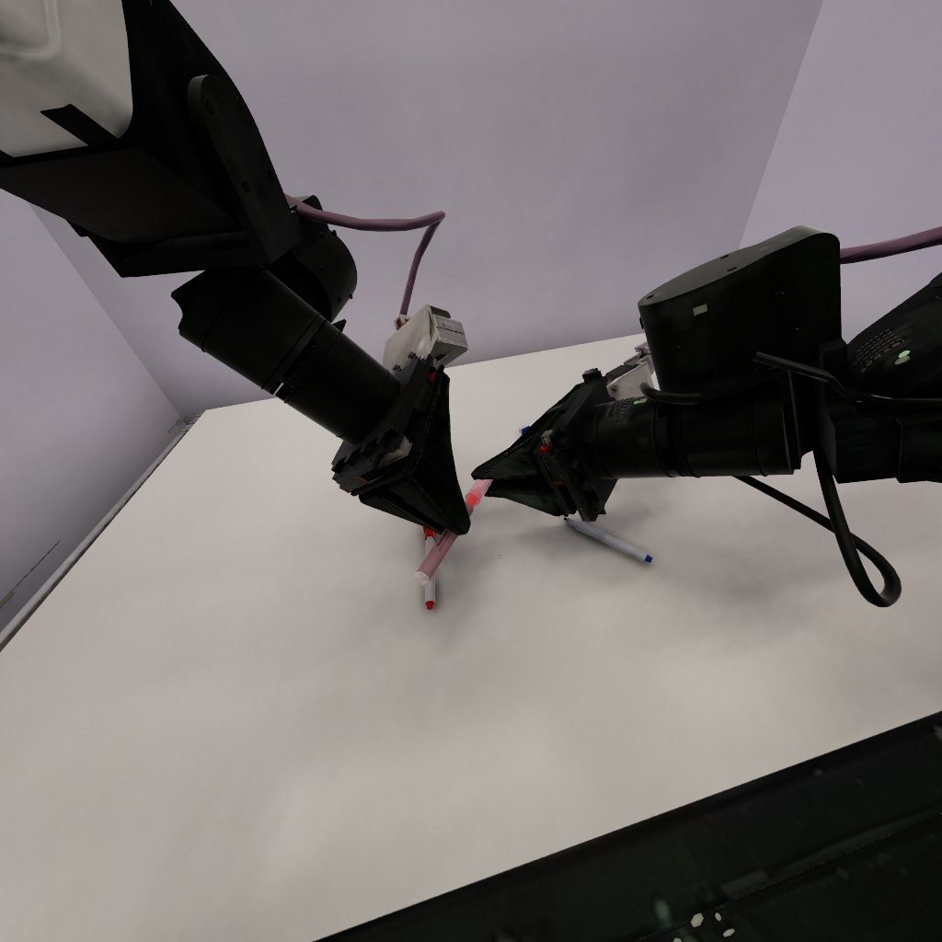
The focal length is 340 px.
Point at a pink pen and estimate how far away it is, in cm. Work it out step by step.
Pixel: (421, 579)
Endpoints: (418, 583), (451, 532)
Size in pixels = √((451 − 418)² + (583 − 532)²) = 61 px
Actual size ≈ 4.4 cm
Distance = focal length × actual size / size in pixels = 340 × 4.4 / 61 = 24.5 cm
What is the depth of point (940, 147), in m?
0.454
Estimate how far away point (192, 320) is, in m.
0.164
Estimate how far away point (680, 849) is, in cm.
18.6
